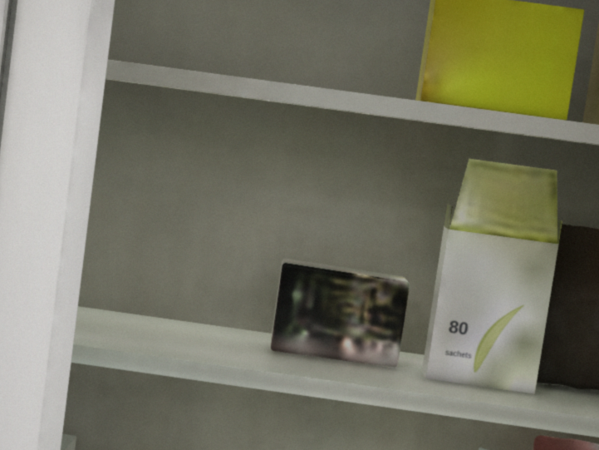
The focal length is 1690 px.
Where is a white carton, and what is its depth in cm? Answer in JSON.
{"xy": [492, 299], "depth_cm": 177.8}
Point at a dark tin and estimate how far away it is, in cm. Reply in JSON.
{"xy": [342, 311], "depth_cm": 183.4}
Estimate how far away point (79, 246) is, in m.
1.31
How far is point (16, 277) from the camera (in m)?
1.50
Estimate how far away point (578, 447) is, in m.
1.87
